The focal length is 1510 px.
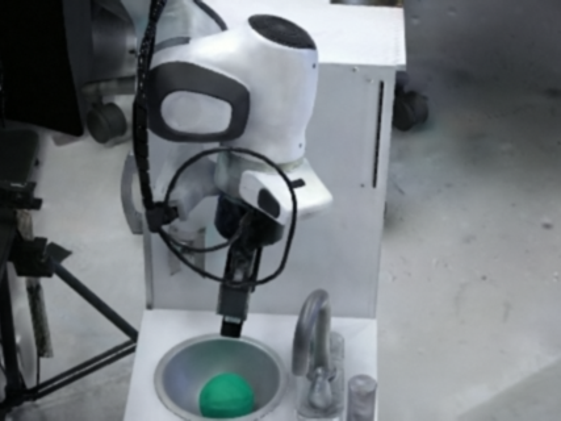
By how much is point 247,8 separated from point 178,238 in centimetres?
29.4

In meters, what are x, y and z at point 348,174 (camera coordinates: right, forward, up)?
(0.082, 1.813, 0.043)

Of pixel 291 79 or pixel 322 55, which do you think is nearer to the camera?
pixel 291 79

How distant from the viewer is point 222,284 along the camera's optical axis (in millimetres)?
1548

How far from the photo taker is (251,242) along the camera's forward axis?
5.098 feet

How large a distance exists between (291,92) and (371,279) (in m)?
0.50

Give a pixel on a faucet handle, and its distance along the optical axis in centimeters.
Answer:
(313, 397), 178.4 centimeters

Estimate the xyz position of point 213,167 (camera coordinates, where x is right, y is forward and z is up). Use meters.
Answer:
(-0.070, 1.574, 0.045)

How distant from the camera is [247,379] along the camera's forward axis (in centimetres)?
191.2

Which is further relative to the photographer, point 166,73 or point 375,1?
point 375,1

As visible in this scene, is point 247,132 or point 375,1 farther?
point 375,1

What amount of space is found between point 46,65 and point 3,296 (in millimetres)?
817

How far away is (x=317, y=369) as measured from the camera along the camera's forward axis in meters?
1.77

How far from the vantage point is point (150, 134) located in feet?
5.87

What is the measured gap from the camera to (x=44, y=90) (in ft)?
9.85

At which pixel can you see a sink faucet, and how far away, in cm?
(312, 317), 170.6 cm

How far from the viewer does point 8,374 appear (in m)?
2.34

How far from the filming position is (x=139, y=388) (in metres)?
1.83

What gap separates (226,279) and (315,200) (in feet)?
0.39
